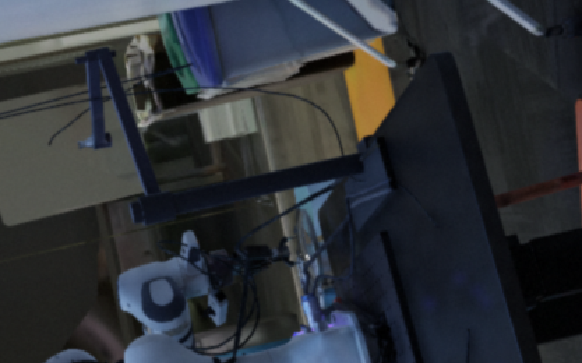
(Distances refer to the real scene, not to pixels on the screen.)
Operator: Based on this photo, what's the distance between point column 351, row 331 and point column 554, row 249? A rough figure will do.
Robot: 0.6 m
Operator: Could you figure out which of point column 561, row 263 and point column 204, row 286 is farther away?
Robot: point column 204, row 286
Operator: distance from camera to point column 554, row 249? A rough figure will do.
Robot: 2.1 m
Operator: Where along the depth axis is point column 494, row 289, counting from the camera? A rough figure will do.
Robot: 2.0 m
